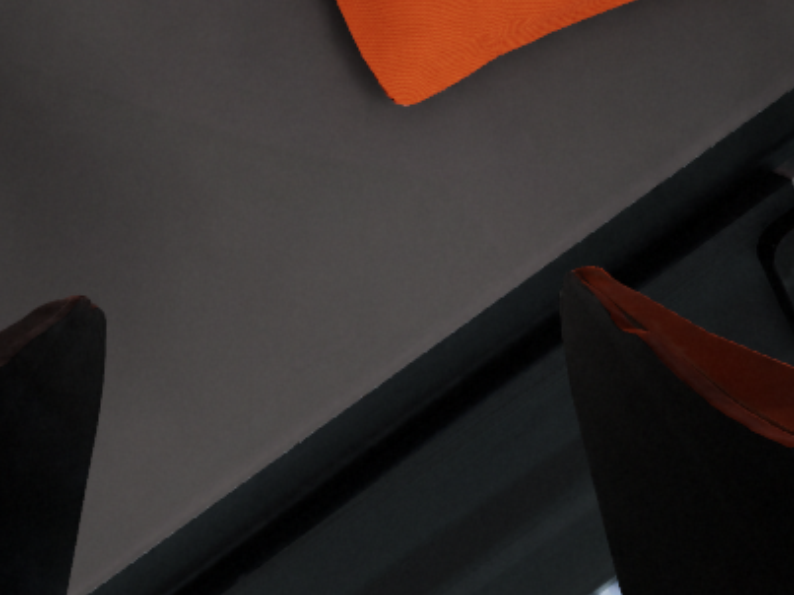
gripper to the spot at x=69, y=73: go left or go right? Left
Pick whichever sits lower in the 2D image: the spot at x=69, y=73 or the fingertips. The fingertips
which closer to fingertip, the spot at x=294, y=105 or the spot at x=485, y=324 The spot at x=294, y=105
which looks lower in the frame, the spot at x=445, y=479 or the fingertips The spot at x=445, y=479
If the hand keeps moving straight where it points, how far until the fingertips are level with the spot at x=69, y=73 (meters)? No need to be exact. Approx. 0.12m
